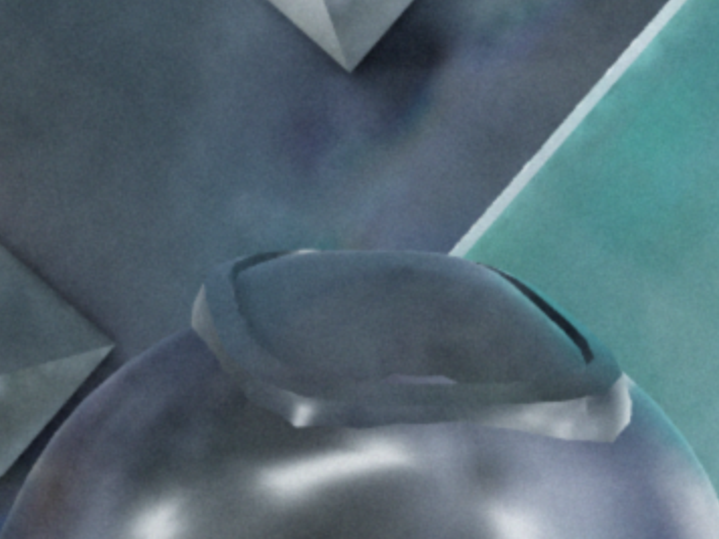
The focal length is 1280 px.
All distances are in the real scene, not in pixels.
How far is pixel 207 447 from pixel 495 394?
0.025 m

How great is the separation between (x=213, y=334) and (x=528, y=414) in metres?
0.032

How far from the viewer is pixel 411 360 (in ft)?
0.368

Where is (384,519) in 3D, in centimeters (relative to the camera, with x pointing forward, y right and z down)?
(10.1, 0.2, 2.0)

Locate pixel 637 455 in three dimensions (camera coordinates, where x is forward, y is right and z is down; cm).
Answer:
(11.4, 2.5, 1.7)

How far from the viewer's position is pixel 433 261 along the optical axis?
0.131 metres

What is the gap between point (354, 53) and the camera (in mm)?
956

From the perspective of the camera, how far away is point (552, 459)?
0.350 feet

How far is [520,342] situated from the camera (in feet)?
0.383

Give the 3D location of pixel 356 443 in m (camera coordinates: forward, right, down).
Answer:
(0.104, 0.000, 0.014)

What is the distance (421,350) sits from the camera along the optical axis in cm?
11.3

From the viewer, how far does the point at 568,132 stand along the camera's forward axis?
236 millimetres

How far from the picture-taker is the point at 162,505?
0.105 m

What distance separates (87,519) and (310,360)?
23mm

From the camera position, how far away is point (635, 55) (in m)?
0.236
